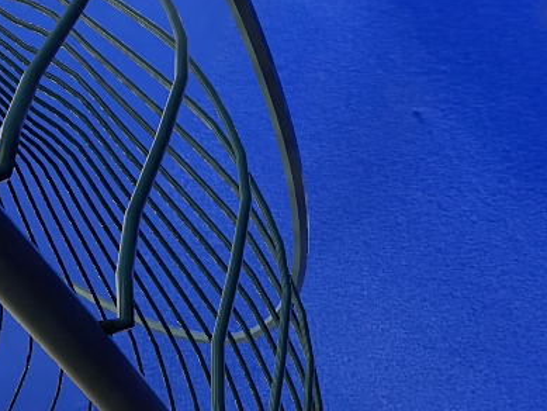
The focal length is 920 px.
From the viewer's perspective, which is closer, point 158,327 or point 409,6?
point 158,327

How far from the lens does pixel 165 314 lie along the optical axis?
40.1cm

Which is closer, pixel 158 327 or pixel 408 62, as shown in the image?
pixel 158 327

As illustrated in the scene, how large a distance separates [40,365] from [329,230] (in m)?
0.140

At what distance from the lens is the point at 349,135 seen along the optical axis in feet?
1.430

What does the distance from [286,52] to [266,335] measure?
310 mm

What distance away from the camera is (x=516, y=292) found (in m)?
0.455

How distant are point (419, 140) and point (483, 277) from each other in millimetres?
75

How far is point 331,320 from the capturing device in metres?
0.424

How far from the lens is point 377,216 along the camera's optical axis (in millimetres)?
436

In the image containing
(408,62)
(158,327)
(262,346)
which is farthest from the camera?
(408,62)

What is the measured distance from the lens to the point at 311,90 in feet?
1.418

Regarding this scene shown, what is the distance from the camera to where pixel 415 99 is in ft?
1.471

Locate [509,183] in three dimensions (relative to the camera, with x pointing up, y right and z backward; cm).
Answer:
(1.1, 12.0, -46.0)

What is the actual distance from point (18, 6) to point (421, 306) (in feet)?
0.735

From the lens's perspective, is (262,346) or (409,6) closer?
(262,346)

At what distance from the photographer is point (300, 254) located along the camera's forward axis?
0.126m

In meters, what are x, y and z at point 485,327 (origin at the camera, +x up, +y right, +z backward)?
(-0.060, 0.105, -0.448)

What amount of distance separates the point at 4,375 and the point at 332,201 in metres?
0.161

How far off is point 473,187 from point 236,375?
150 millimetres

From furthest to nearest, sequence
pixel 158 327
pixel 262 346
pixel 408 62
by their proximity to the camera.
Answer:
pixel 408 62
pixel 262 346
pixel 158 327

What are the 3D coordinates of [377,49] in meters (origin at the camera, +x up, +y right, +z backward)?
(0.075, 0.050, -0.445)

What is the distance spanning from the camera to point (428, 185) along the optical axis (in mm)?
446
